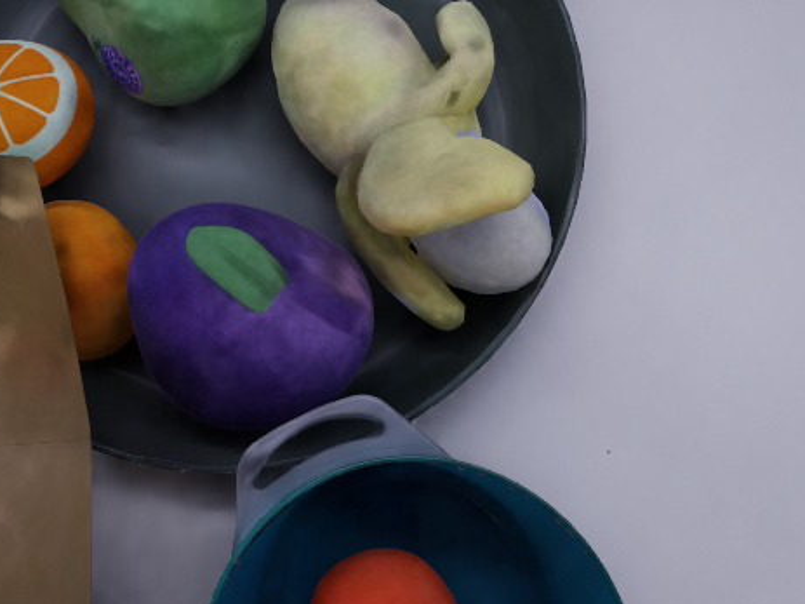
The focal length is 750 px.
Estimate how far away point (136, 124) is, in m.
0.29
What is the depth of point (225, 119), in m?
0.29
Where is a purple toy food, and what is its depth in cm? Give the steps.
Location: (265, 340)
Edges: (130, 315), (373, 315)
Apparent size = 373 - 130 = 243 px
Physical size ≈ 7.4 cm
Distance = focal length × physical size / apparent size = 750 × 7.4 / 243 = 22.8 cm
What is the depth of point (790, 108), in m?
0.29
